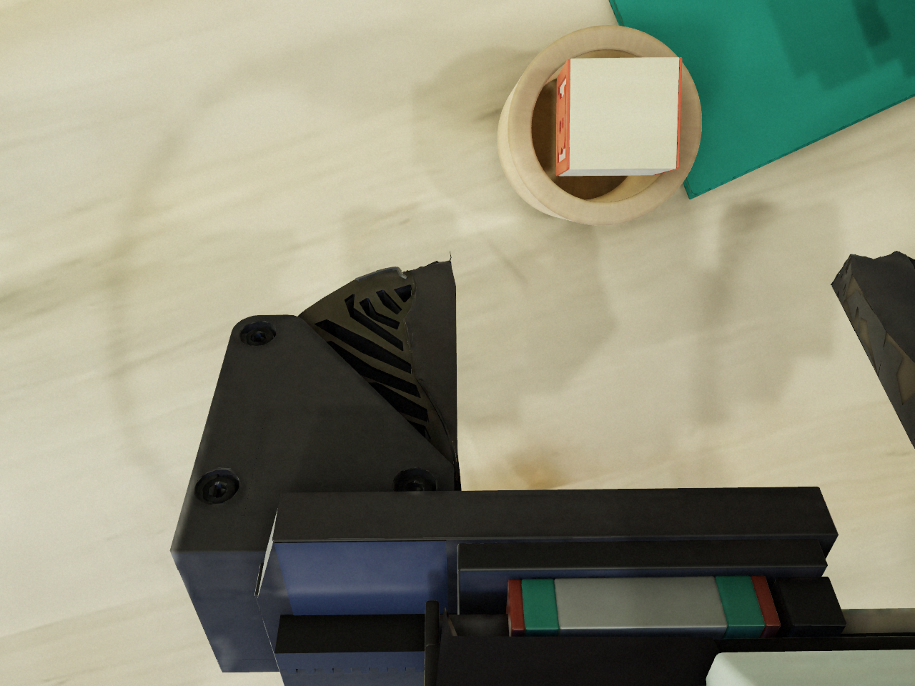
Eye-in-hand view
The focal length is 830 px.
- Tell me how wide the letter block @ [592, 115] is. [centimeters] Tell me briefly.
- Measured across, the letter block @ [592, 115] comes to 3.6 centimeters.
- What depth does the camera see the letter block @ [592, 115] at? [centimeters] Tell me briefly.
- Looking through the camera, the letter block @ [592, 115] is about 22.0 centimeters away.
